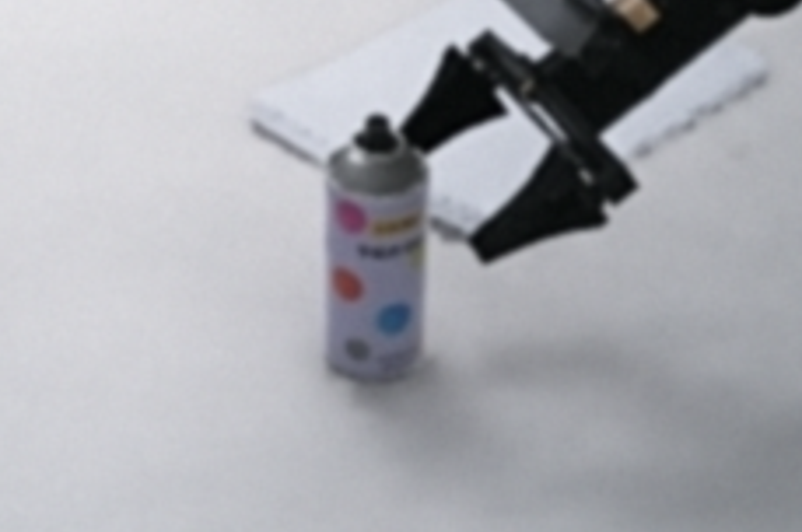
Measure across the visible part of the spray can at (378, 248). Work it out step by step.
Real size ≈ 5.9 cm
Opposite edges: (322, 247), (426, 250)
Size in pixels = √((426 − 322)² + (250 − 247)²) = 104 px
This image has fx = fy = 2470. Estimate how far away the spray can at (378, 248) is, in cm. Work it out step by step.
Distance = focal length × real size / size in pixels = 2470 × 5.9 / 104 = 140.1 cm
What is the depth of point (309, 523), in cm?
132.9
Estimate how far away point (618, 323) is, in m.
1.482
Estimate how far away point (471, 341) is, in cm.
146.8
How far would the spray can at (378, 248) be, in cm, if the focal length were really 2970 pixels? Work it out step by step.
Distance = focal length × real size / size in pixels = 2970 × 5.9 / 104 = 168.5 cm
